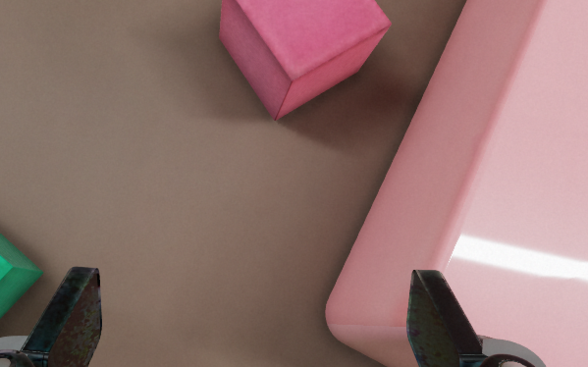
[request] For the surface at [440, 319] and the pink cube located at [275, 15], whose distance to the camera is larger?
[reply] That would be the pink cube located at [275, 15].
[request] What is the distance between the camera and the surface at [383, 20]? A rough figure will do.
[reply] 28 centimeters or so.
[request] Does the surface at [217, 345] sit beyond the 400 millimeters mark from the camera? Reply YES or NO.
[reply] NO
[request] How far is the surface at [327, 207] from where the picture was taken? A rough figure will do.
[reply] The camera is 31 centimeters from the surface at [327, 207].
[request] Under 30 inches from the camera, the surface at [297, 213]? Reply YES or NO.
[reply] YES
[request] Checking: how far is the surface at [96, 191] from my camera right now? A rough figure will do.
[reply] I'd estimate 29 centimeters.
